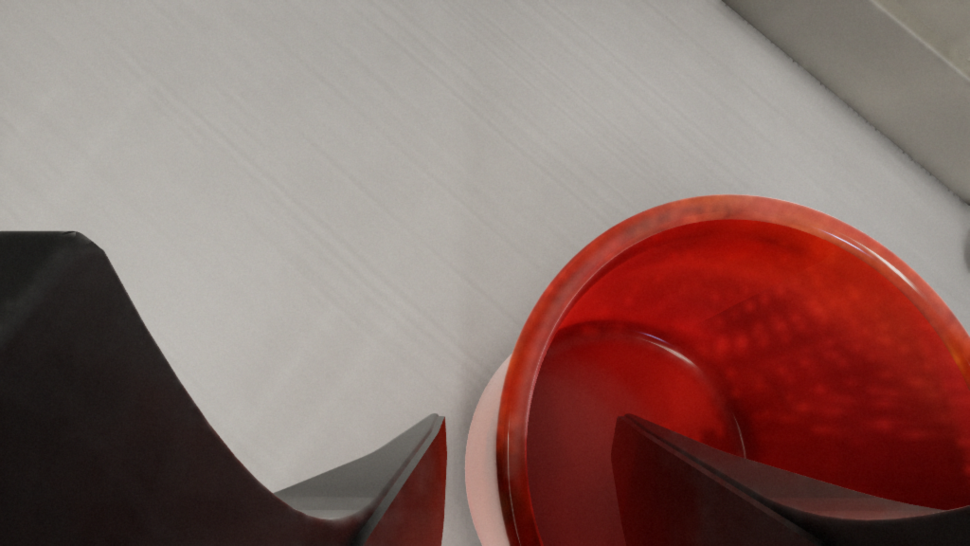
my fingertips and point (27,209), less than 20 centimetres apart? Yes
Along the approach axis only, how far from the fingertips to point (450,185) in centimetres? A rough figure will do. About 10 centimetres, forward only.
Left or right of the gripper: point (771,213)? I'm going with right.
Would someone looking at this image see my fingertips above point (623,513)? Yes.
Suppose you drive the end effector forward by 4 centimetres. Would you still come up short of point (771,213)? No
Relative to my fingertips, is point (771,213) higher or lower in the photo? In the photo, point (771,213) appears higher than the fingertips.
